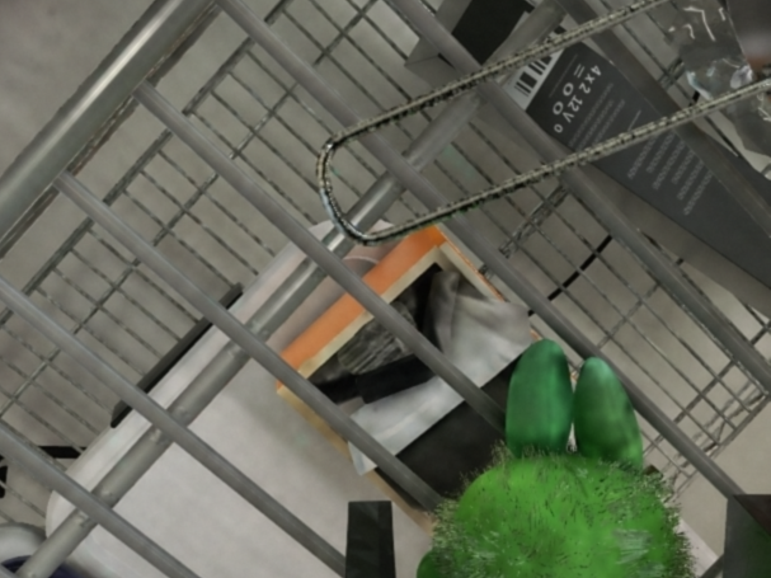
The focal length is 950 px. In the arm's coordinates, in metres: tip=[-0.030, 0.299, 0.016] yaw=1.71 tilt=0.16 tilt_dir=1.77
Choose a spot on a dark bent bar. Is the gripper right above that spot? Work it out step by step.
Dark bent bar: pixel (381, 386)
Spot straight below the gripper: (528, 510)
Error right in the image ≈ 0.030 m, after correcting for the viewing angle (in raw pixels, the point is left of the landing spot)
Error up in the image ≈ -0.073 m, after correcting for the viewing angle (in raw pixels, the point is above the landing spot)
Image right, in the arm's axes = (cos(yaw), sin(yaw)) = (cos(1.71), sin(1.71)) = (-0.139, 0.990)
Image up, in the arm's axes = (-sin(yaw), cos(yaw)) = (-0.990, -0.139)
Move = error right · image right + error up · image up = 0.030 · (-0.139, 0.990) + (-0.073) · (-0.990, -0.139) = (0.068, 0.040) m
Goal = tip + move = (-0.030, 0.299) + (0.068, 0.040) = (0.038, 0.339) m
Distance to move = √(0.068² + 0.040²) = 0.079 m
Lined up (within 0.02 m)? 0.079 ≥ 0.02, so no
